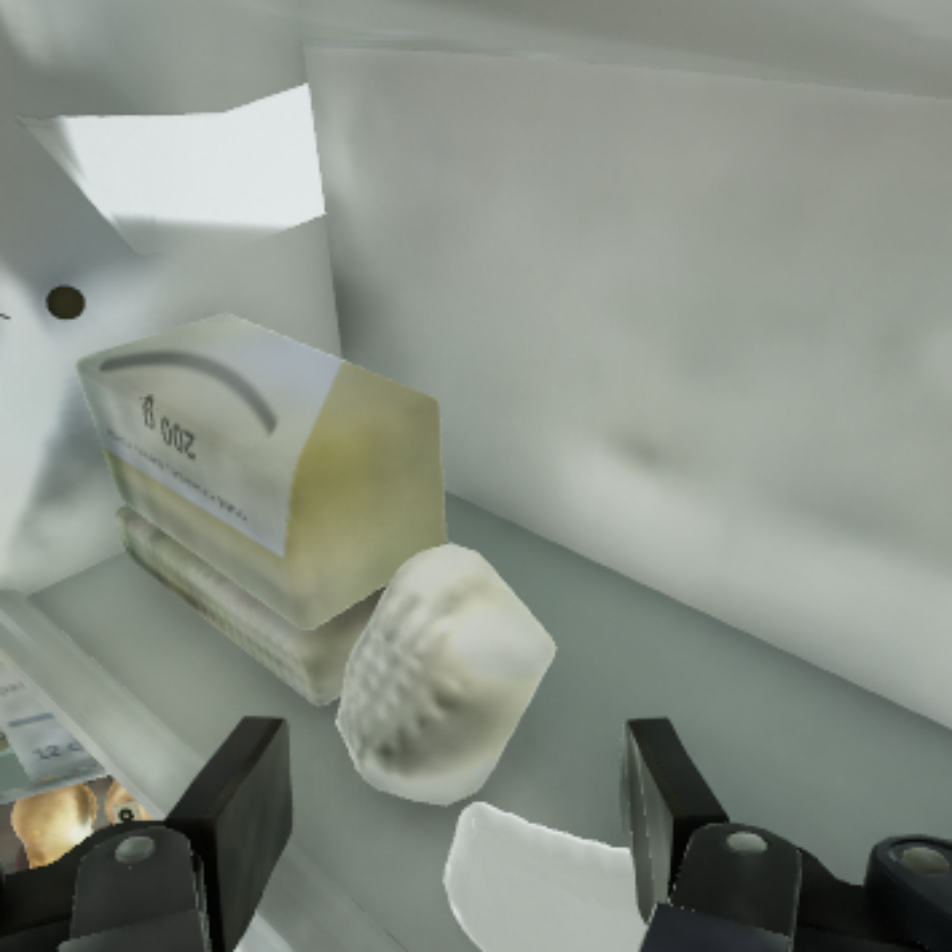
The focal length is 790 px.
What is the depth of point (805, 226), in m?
0.143
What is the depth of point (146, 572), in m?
0.217
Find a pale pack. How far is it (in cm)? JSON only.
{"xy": [282, 500], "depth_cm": 14.7}
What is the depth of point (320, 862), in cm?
14.6
